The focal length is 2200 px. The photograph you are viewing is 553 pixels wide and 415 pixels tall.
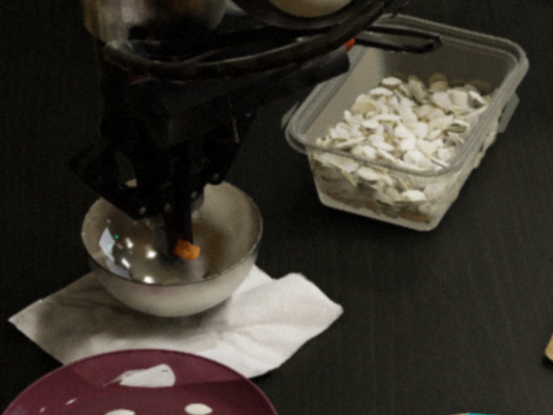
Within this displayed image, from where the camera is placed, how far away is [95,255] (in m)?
1.514

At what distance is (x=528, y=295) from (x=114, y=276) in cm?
29.1

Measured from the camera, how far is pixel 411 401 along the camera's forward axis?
1443mm

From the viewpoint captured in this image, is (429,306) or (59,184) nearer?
(429,306)

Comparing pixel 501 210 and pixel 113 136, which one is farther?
pixel 501 210

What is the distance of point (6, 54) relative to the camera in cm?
177.7

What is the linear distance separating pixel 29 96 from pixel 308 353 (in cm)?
37.7

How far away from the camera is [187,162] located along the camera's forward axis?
1.403 metres

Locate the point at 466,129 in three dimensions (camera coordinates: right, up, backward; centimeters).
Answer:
(14.1, 5.8, -162.7)

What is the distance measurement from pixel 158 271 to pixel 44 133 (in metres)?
0.201

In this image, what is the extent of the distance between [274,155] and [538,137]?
0.202m

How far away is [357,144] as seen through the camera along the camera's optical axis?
161.7 centimetres

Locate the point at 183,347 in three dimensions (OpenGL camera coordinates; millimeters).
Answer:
(-63, -94, -1481)

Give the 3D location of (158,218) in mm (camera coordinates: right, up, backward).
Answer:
(-76, -7, -1424)

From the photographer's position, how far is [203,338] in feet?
4.890

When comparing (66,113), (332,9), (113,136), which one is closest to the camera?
(332,9)

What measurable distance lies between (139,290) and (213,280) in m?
0.049

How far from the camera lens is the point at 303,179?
1.636 metres

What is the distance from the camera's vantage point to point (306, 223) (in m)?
1.595

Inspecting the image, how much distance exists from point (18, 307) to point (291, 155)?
0.256 m

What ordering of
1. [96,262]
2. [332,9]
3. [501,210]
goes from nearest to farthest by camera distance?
[332,9], [96,262], [501,210]

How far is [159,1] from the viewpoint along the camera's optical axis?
4.230 ft

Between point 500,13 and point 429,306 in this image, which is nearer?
point 429,306
